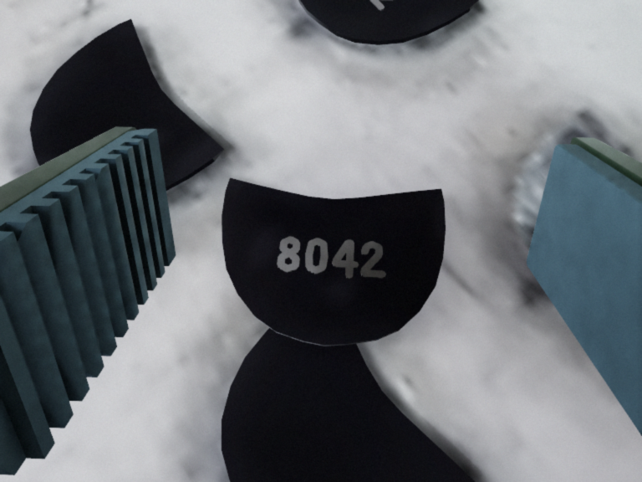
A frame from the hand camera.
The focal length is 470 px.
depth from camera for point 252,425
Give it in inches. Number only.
3.9
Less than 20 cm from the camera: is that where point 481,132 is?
yes
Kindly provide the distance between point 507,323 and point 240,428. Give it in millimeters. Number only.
63
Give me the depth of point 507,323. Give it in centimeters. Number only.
10.7
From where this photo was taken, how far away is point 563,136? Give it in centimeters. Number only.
12.2
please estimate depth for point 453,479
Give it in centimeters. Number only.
9.5
